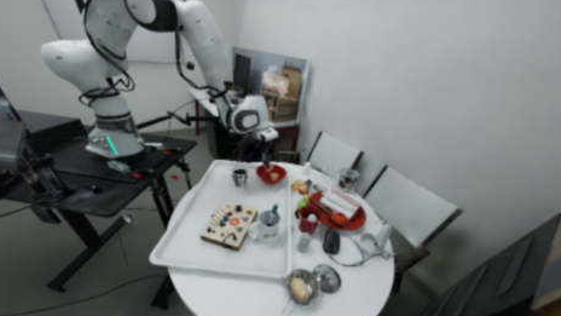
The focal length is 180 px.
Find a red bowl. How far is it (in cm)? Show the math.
Location: (279, 171)
Endpoints: (257, 174), (286, 174)
Apparent size = 286 - 257 = 29 px
True size ≈ 15.7 cm
Distance from the camera = focal length * true size / apparent size = 180 * 15.7 / 29 = 97.4 cm
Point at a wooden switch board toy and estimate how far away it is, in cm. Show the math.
Location: (215, 228)
Endpoints: (217, 245), (239, 203)
Apparent size = sqrt((239 - 217)^2 + (245 - 203)^2) = 47 px
True size ≈ 18.4 cm
Distance from the camera = focal length * true size / apparent size = 180 * 18.4 / 47 = 70.5 cm
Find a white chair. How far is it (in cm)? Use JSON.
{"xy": [405, 216], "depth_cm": 110.4}
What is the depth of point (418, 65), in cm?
103.7
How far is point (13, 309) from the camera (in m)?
1.03
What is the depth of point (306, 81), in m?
1.68
